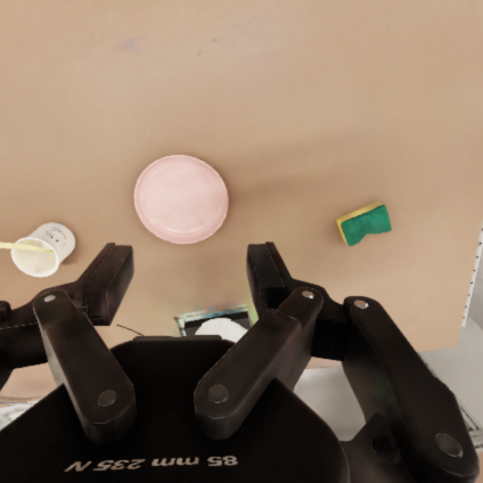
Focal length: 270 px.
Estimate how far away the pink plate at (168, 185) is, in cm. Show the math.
Real size ≈ 19.9 cm
Opposite edges: (134, 199), (227, 199)
Apparent size = 227 − 134 = 93 px
Depth = focal length × real size ÷ apparent size = 270 × 19.9 ÷ 93 = 57.8 cm
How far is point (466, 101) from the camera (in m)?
0.538
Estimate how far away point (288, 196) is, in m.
0.609
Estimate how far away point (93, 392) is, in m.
0.065
